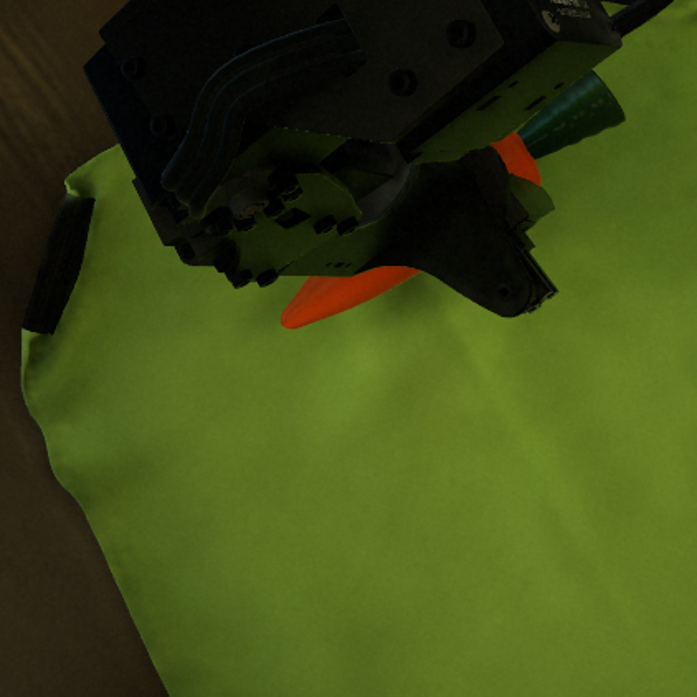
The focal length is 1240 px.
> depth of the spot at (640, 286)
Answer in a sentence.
It's roughly 42 cm from the lens.
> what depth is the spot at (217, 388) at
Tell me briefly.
Roughly 44 cm.
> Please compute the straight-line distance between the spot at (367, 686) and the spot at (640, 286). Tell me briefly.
Roughly 16 cm in a straight line.
